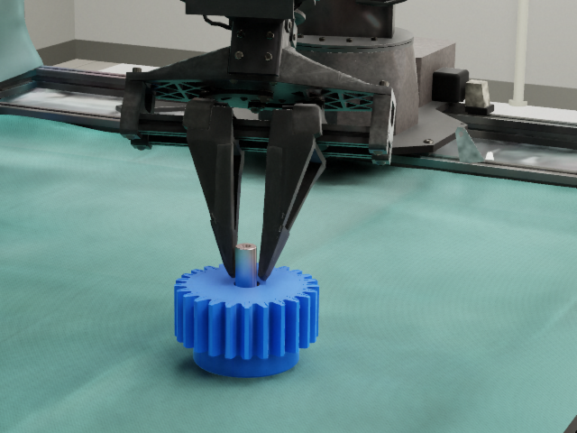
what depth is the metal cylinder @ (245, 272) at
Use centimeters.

~89.7cm

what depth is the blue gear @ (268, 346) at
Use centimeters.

~87.7cm

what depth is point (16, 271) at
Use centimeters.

~106.6cm

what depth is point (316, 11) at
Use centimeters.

~133.9cm

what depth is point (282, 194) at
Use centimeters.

~88.8cm

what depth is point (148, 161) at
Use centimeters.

~135.7cm

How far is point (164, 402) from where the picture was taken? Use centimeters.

~85.5cm

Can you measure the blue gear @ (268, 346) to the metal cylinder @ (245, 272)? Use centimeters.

~4.6cm

